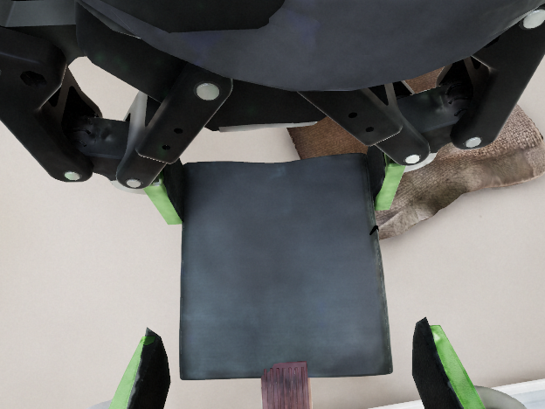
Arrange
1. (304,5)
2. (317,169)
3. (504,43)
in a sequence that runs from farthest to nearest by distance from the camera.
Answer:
(317,169) > (504,43) > (304,5)

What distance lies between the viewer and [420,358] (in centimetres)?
13.9

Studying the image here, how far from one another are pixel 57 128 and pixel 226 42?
81 mm

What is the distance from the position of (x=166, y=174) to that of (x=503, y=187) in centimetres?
27.9

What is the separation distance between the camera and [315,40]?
69 mm

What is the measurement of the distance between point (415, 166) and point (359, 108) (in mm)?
56

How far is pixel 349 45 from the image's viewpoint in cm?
6.9

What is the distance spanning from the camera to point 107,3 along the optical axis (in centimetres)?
7.0

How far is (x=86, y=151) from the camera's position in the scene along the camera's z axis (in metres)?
0.144

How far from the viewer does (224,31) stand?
0.069m

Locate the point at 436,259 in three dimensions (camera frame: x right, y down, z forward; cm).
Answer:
(12.2, 4.1, 32.7)

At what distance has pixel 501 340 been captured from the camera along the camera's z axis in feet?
1.020

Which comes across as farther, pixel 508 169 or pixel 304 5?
pixel 508 169

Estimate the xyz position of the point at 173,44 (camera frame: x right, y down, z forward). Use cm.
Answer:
(-1.6, -2.6, 7.1)

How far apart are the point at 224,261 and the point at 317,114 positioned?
3.01 inches

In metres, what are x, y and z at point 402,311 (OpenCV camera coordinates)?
(0.095, 0.078, 0.319)

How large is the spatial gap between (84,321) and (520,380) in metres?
0.318

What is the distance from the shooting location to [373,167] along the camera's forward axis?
17.5 cm

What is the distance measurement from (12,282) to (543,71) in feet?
1.494

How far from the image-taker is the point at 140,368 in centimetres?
13.0

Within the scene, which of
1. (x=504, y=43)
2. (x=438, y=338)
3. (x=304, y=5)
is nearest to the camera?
(x=304, y=5)

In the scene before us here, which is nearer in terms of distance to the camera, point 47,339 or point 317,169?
point 317,169

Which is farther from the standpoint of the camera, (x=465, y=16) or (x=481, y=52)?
(x=481, y=52)
